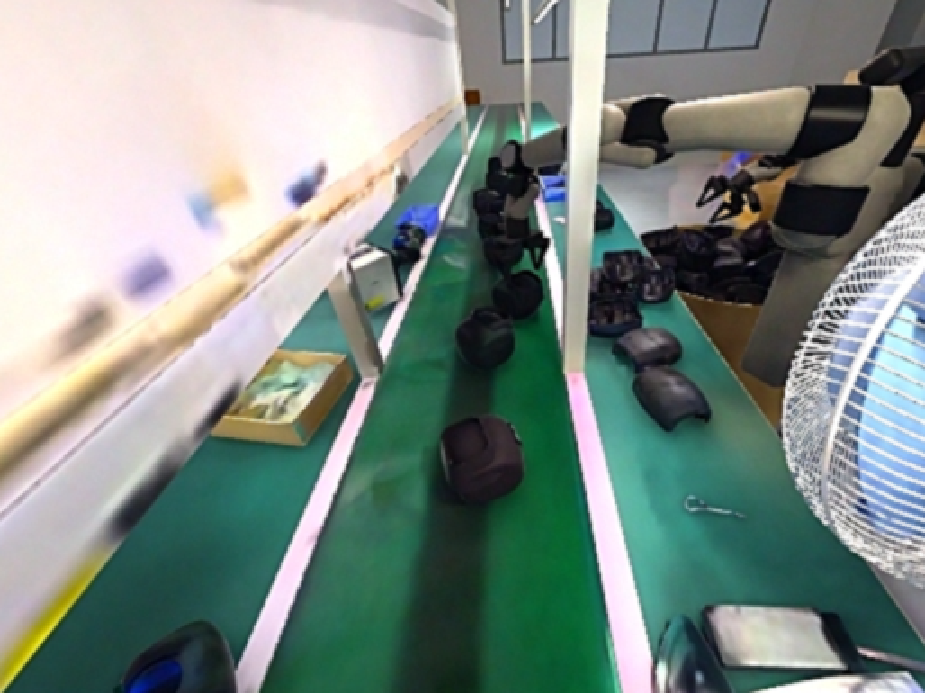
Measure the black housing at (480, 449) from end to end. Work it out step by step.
Physical size ≈ 12.8 cm
Edge pixels: (472, 416), (493, 500)
Apparent size = √((493 - 472)² + (500 - 416)²) = 87 px
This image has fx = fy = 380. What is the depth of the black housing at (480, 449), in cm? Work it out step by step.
Depth = focal length × physical size / apparent size = 380 × 12.8 / 87 = 55.9 cm
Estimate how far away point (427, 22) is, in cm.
147.6
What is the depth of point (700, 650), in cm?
40.1
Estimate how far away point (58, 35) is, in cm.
26.3
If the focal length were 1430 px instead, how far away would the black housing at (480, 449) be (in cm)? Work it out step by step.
Depth = focal length × physical size / apparent size = 1430 × 12.8 / 87 = 210.4 cm
